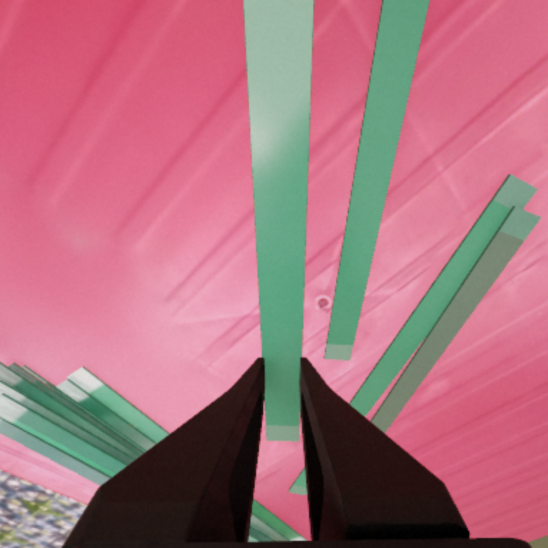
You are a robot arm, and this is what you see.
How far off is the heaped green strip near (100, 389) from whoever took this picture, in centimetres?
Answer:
approx. 18.2 cm
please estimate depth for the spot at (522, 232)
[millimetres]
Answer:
approx. 124 mm
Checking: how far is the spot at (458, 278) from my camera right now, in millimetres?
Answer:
approx. 137 mm
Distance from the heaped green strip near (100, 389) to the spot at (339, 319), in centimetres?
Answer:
approx. 17.9 cm
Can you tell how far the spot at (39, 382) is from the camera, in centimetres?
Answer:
approx. 17.9 cm
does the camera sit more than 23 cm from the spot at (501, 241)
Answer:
no
